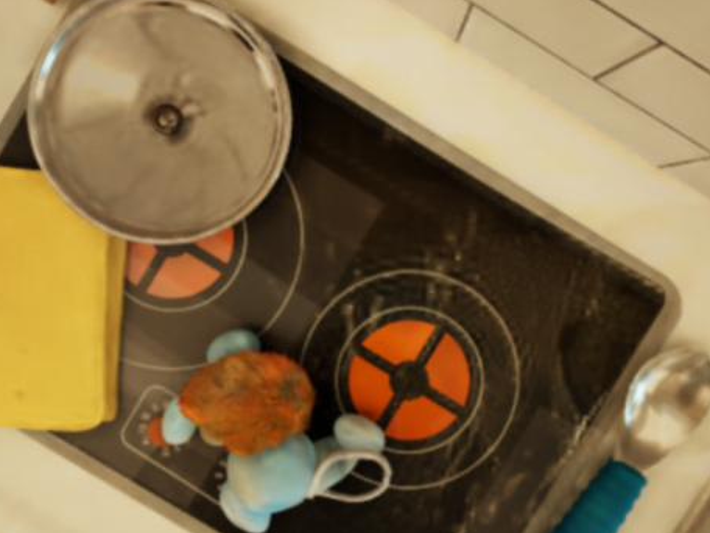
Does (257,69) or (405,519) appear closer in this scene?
(257,69)

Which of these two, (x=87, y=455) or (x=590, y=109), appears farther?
(x=87, y=455)

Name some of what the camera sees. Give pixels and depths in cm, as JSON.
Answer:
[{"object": "plush toy", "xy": [263, 420], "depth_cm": 17.7}, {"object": "silver pot lid", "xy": [136, 75], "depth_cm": 18.9}]

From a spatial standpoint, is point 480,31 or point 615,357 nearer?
point 480,31

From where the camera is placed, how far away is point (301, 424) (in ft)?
0.64

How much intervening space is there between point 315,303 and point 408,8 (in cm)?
12.5

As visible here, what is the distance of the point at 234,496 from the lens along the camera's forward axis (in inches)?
7.75

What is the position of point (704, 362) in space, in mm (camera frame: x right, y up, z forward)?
(143, -39, 203)

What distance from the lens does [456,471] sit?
0.695ft

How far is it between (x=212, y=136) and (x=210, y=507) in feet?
0.50

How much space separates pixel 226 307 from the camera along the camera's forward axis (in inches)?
8.19

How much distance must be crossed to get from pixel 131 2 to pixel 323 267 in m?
0.12

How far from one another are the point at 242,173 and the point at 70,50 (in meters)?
0.08

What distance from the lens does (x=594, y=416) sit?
209 mm

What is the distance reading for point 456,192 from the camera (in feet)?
0.66

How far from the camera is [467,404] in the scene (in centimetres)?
20.9

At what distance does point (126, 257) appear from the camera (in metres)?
0.21

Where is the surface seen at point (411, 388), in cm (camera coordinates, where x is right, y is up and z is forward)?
(2.4, -5.0, 20.9)
